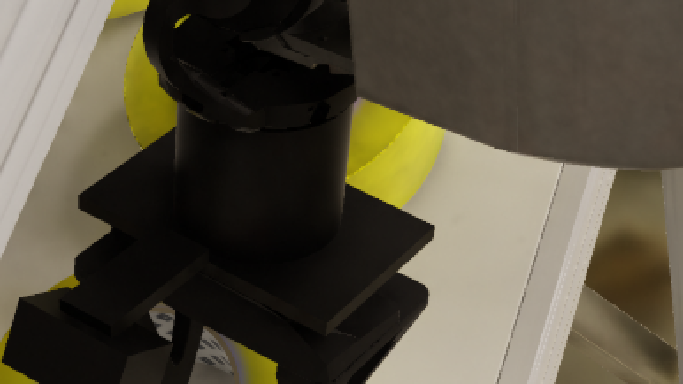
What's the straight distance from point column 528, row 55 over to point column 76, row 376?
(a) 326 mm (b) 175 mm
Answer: b
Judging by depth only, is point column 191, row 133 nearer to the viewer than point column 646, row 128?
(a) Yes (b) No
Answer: b
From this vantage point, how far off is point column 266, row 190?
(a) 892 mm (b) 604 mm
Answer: b
